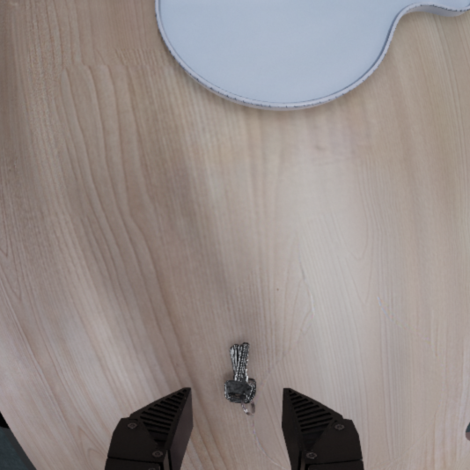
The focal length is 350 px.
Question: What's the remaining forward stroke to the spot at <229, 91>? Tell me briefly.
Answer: Something like 2.2 centimetres.

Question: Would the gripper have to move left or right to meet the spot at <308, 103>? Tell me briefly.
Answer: Right, no doubt.

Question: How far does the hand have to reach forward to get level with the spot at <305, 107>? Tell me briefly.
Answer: The spot at <305, 107>: 3.2 centimetres.

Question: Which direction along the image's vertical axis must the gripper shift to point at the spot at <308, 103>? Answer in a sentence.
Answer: Head up to aim at the spot at <308, 103>.

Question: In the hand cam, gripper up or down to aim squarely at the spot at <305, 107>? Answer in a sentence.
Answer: Go up.

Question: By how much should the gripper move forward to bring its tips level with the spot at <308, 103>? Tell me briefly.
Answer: Close to 2.0 centimetres.

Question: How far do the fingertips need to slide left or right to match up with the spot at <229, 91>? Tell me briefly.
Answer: Should be 0.6 centimetres to the left.

